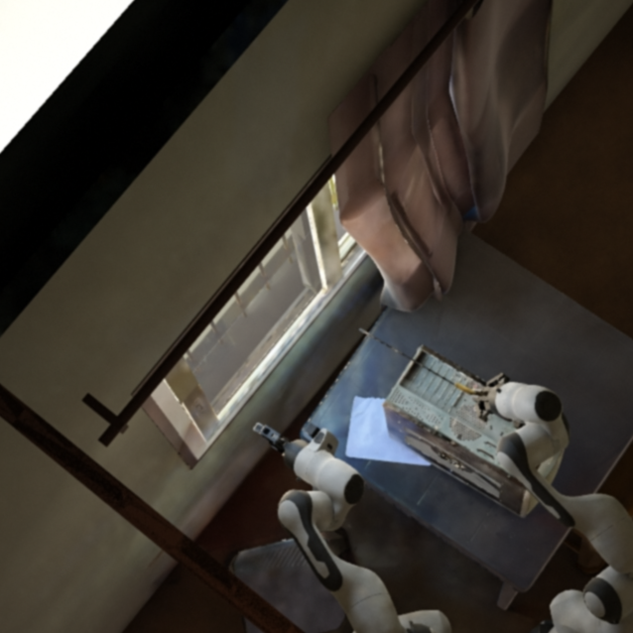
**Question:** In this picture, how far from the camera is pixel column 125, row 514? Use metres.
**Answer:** About 2.67 m.

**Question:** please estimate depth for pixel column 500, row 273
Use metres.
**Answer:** About 4.83 m.

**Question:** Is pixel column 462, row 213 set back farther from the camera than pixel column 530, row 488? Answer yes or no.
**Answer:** Yes.

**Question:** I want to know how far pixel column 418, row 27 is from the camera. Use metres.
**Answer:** About 3.56 m.

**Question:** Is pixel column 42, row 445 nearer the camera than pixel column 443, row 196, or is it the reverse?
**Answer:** Pixel column 42, row 445.

